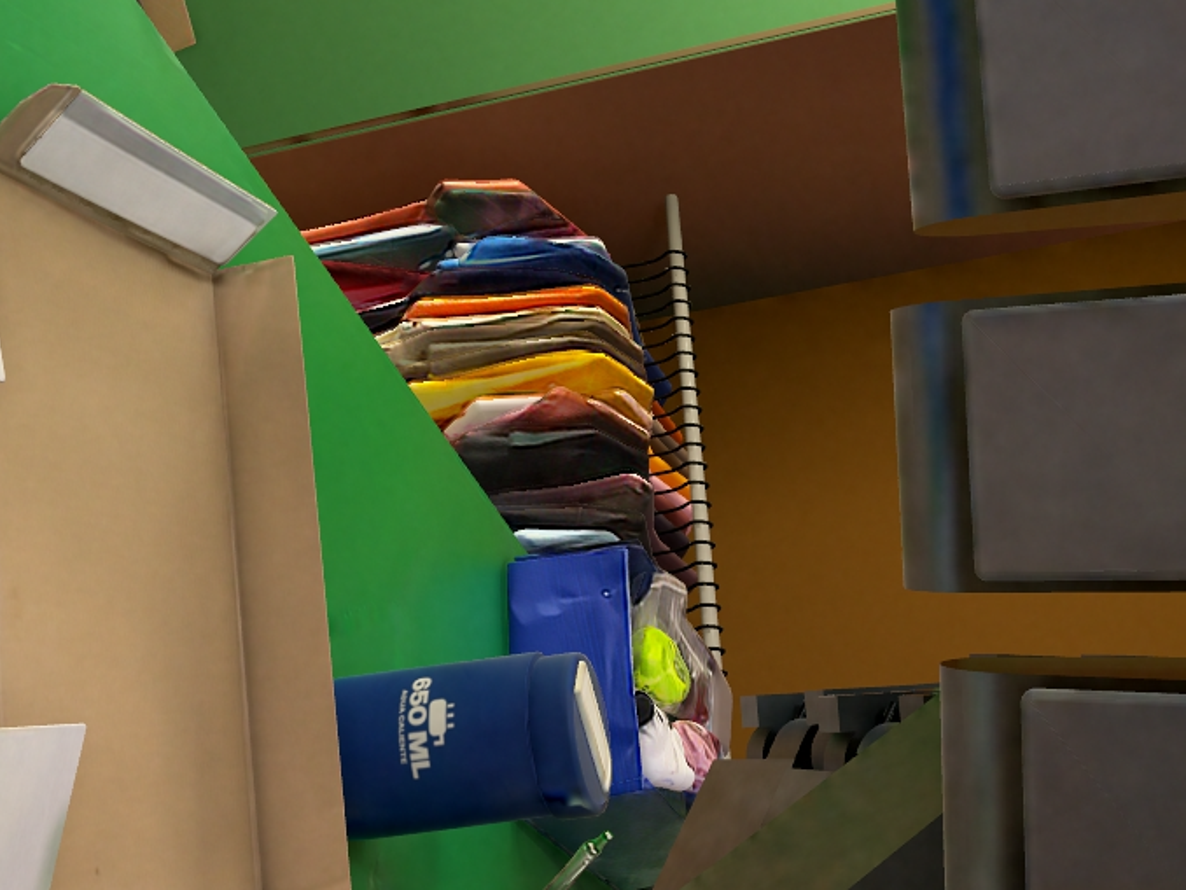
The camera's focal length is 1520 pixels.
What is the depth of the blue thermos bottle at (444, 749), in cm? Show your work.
True size ≈ 8.3 cm
Edges: (434, 664), (455, 828)
Size in the image = sqrt((455 - 434)^2 + (828 - 664)^2) = 165 px
Depth = focal length * true size / size in the image = 1520 * 8.3 / 165 = 76.5 cm
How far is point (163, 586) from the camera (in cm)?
65.8
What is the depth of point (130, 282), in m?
0.68
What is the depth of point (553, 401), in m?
2.10
